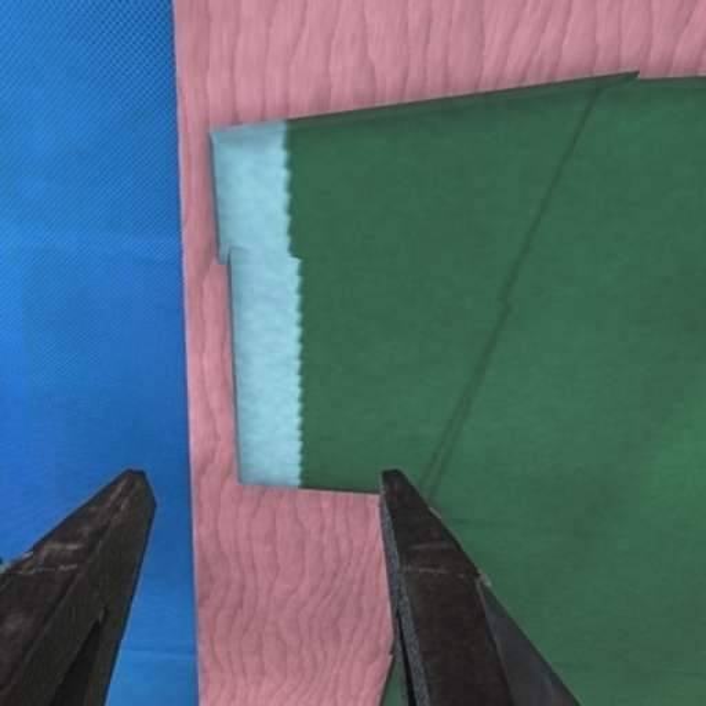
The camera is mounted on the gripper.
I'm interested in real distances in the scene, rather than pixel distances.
spatial distance pixel <686, 297> to pixel <283, 432>:
96 mm
depth of pixel <116, 538>:
118 mm
pixel <448, 437> camera distance:
182 mm
camera depth of pixel <615, 2>:
122 mm
real distance pixel <615, 2> to pixel <448, 437>:
101 mm
more distant: pixel <396, 426> or pixel <686, 297>:
pixel <396, 426>
depth to pixel <283, 432>:
180 mm
